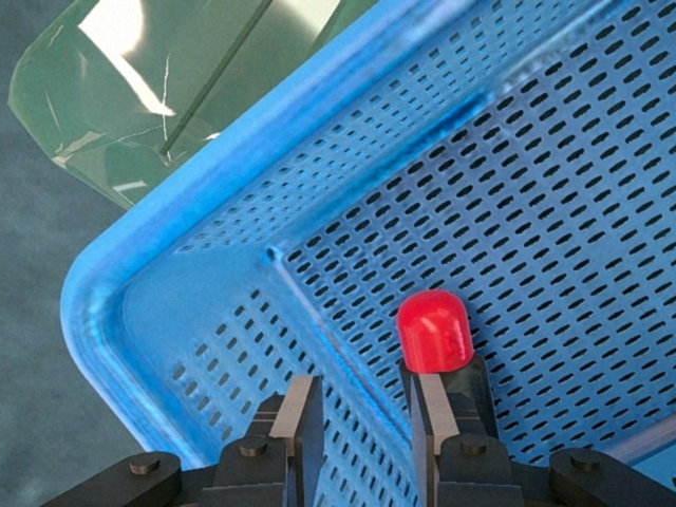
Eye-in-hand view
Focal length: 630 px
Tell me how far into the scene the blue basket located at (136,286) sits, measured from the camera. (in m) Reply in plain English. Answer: Roughly 0.223 metres from the viewpoint.
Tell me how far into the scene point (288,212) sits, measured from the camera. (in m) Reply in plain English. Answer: Roughly 0.269 metres from the viewpoint.
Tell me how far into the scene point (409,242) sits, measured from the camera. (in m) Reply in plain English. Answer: Roughly 0.290 metres from the viewpoint.
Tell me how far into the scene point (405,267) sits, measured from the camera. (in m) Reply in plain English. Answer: Roughly 0.294 metres from the viewpoint.
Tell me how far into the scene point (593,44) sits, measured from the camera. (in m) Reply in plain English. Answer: Roughly 0.256 metres from the viewpoint.
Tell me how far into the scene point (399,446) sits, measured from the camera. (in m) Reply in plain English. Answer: Roughly 0.318 metres from the viewpoint.
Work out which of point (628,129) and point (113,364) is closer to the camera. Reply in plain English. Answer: It's point (113,364).
